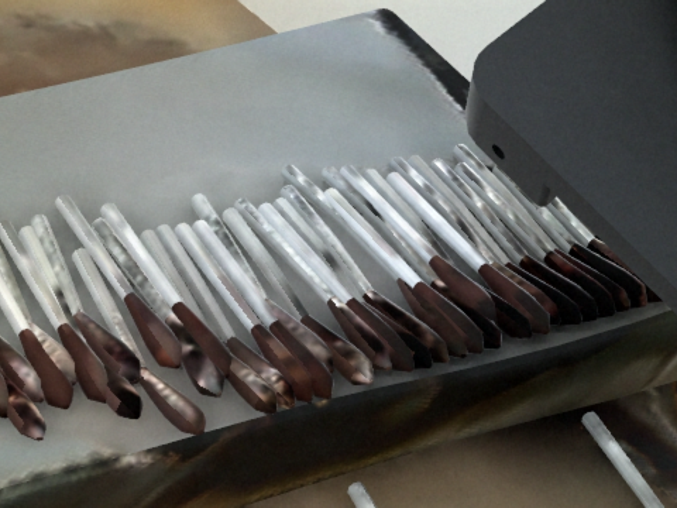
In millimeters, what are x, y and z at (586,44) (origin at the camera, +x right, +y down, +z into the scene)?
(34, -29, 243)

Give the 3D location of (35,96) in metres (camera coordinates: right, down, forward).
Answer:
(-0.074, -0.039, 0.441)

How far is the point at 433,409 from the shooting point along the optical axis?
38.3 centimetres

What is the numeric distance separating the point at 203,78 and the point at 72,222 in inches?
2.47

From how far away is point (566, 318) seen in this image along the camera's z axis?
385 millimetres

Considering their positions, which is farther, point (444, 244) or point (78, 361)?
point (444, 244)

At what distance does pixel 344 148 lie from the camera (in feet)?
1.408

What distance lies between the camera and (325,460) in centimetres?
38.2

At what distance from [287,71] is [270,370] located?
10.6 cm

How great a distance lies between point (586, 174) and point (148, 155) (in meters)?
0.206

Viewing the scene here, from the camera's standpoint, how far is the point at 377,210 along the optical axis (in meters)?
0.410

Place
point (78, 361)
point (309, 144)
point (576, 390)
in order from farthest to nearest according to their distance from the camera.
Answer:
point (309, 144), point (576, 390), point (78, 361)

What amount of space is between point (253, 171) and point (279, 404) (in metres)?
0.075

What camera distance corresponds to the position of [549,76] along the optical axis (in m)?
0.241

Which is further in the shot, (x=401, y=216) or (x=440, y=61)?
(x=440, y=61)

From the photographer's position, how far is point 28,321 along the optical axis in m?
0.383

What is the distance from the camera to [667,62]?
9.53 inches
